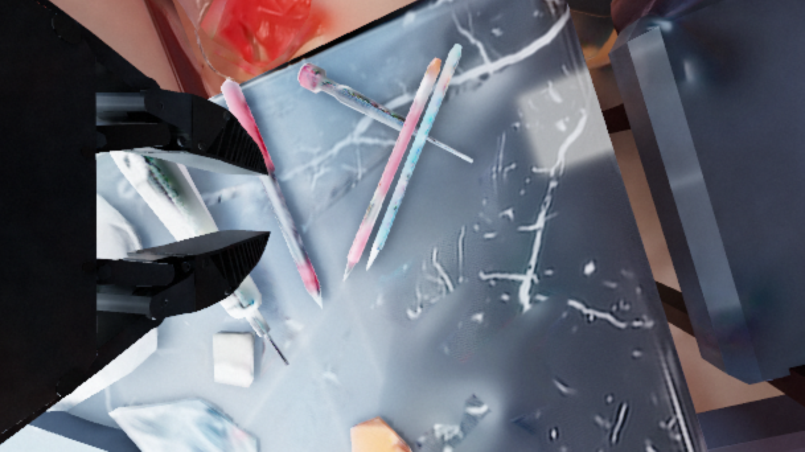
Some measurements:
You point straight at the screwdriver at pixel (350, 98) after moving 55 mm right and 67 mm up.
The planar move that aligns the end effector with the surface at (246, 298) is 21 mm left and 67 mm down.
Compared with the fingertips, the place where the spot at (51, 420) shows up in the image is lower.
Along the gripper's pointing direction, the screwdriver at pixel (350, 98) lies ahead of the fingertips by 28 mm.
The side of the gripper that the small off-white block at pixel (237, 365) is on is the left.
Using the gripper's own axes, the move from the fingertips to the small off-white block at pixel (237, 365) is 39 mm left, 125 mm down and 49 mm forward.
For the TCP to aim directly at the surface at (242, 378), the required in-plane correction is 35 mm left and 136 mm down.
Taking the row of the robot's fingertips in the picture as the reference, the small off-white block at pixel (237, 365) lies below it.
